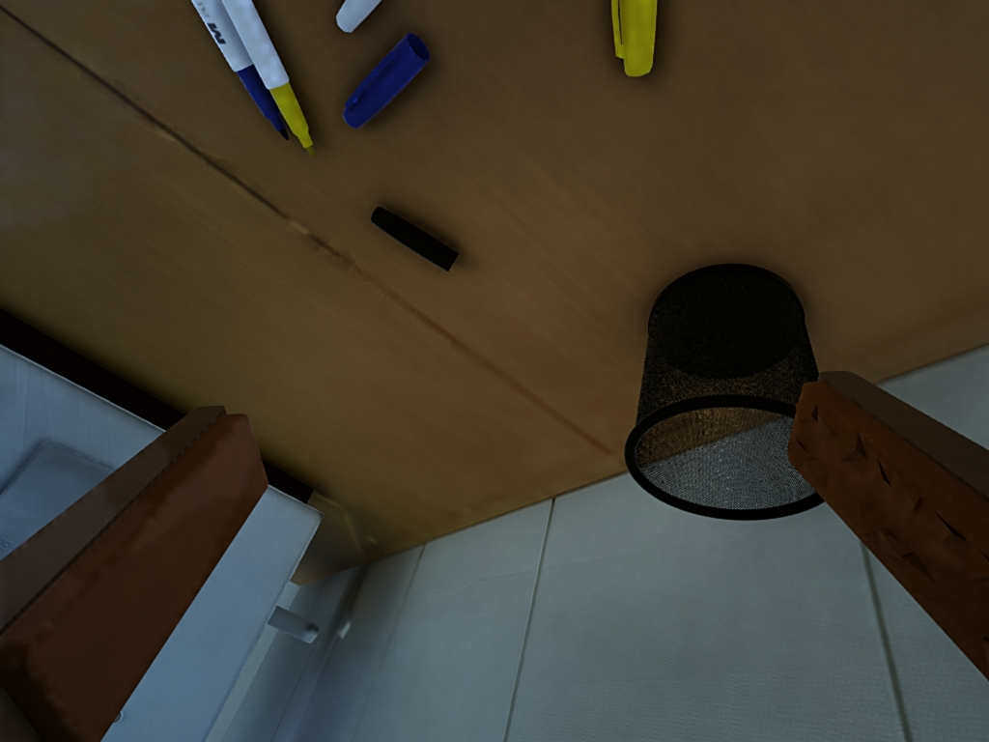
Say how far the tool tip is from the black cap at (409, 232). ~237 mm
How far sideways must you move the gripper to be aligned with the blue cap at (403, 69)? left 44 mm
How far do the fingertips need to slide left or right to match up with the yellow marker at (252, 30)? left 114 mm
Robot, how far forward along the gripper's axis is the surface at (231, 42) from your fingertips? ~218 mm
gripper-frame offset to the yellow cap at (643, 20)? right 51 mm, up 77 mm, forward 165 mm
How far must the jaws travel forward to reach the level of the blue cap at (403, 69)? ~197 mm
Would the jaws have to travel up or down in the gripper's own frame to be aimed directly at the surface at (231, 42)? up
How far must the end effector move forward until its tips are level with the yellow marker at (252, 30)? ~213 mm
